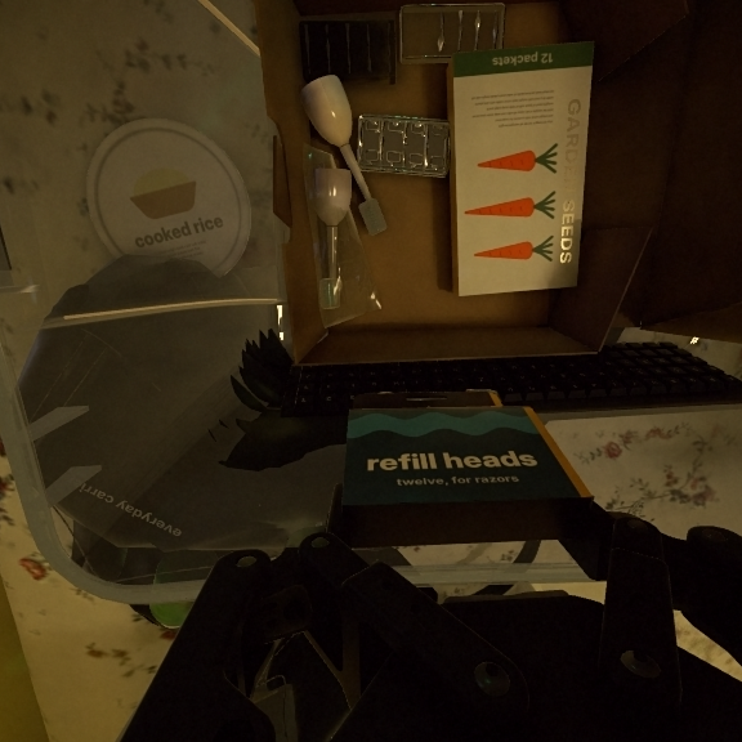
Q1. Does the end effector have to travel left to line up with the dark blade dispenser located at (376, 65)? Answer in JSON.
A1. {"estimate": true}

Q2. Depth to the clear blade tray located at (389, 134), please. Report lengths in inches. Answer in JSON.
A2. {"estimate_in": 12.9}

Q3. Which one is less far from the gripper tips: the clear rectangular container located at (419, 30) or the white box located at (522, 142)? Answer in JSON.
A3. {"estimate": "white box"}

